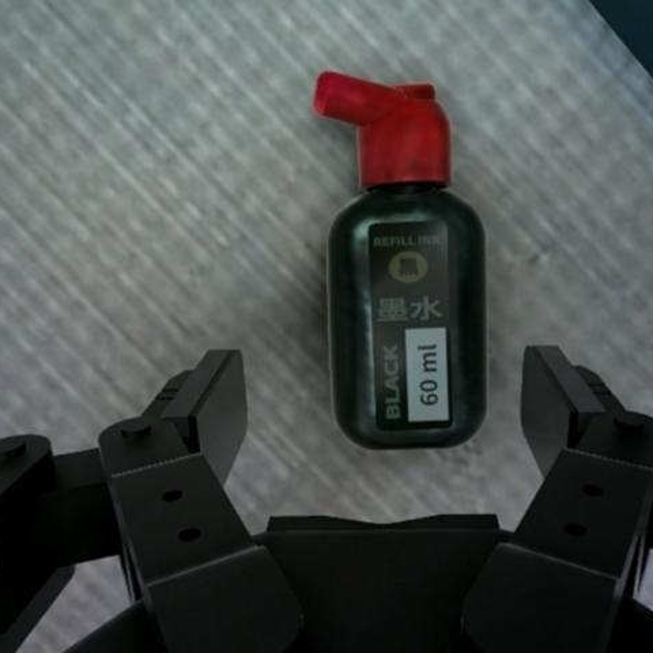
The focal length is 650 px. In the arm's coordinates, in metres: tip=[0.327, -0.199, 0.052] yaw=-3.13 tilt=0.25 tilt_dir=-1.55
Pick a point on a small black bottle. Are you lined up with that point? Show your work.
Small black bottle: at (407, 328)
Going straight down, the gripper lands at: (383, 365)
Error right in the image ≈ 0.007 m
Error up in the image ≈ 0.011 m
Image right, in the arm's axes = (cos(yaw), sin(yaw)) = (cos(-3.13), sin(-3.13)) = (-1.000, -0.012)
Image up, in the arm's axes = (-sin(yaw), cos(yaw)) = (0.012, -1.000)
Move = error right × image right + error up × image up = 0.007 × (-1.000, -0.012) + 0.011 × (0.012, -1.000) = (-0.007, -0.011) m
New position = tip + move = (0.327, -0.199) + (-0.007, -0.011) = (0.320, -0.210) m
Length of the move = √((-0.007)² + (-0.011)²) = 0.013 m
Lined up (within 0.02 m)? 0.013 < 0.02, so yes
